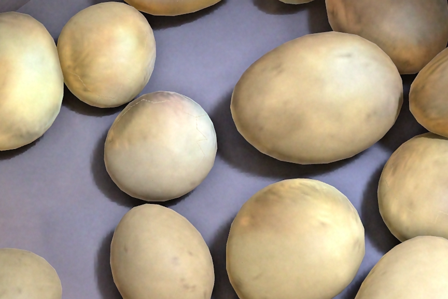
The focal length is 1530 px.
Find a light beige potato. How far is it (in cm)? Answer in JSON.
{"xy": [150, 266], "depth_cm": 42.8}
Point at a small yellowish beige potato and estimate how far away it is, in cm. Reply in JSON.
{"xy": [430, 175], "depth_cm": 43.5}
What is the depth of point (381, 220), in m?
0.454
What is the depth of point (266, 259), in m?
0.425
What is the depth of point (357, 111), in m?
0.439
